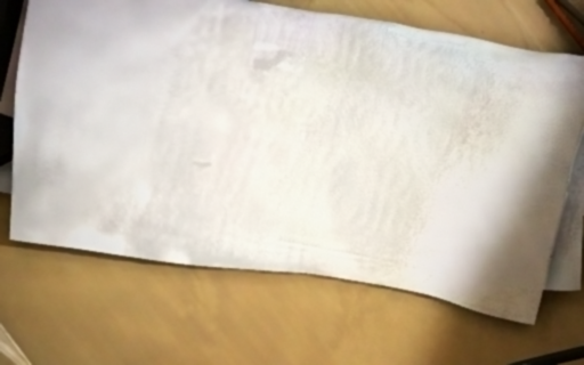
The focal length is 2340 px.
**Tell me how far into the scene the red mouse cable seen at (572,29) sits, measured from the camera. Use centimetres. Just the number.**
118.1

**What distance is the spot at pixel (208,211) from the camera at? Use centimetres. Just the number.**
116.3

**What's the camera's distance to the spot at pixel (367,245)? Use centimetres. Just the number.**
116.3

